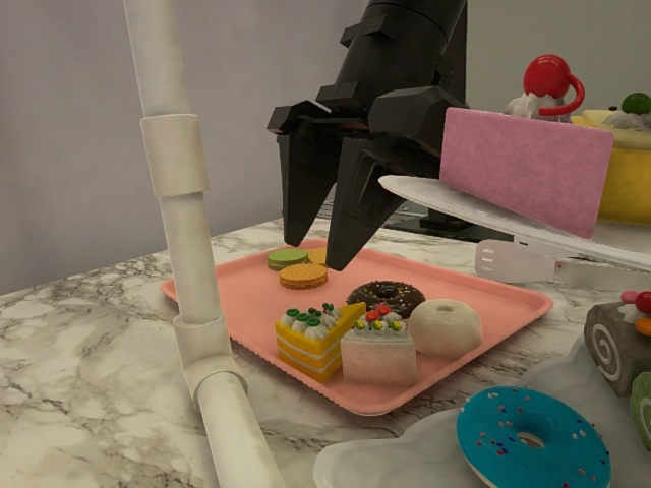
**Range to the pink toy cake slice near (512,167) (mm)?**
146 mm

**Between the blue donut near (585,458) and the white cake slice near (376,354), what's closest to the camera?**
the blue donut

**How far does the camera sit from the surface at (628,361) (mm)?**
246 mm

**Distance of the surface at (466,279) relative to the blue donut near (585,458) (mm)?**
255 mm

